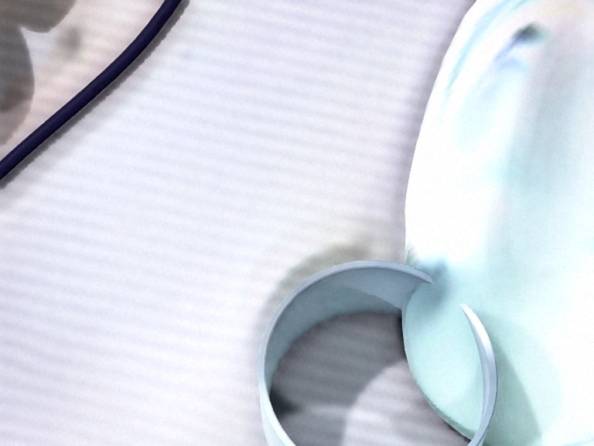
Between the tape core at pixel x=324, y=296 and the dark navy power cord at pixel x=116, y=70, how far is it?
=> It comes to 12.9 centimeters.
So is the dark navy power cord at pixel x=116, y=70 further from the camera than 40 centimeters, would you say? (yes/no)
=> Yes.
Estimate depth: point x=418, y=279.
=> Looks like 64.6 centimeters.
What is the depth value of point x=500, y=90?
=> Depth: 65.4 centimeters.
Compute the depth of the tape core at pixel x=324, y=296 in camera coordinates.
=> It's roughly 66.4 centimeters from the lens.
What distance is point x=80, y=33 from the camera at?
=> That's 73.3 centimeters.
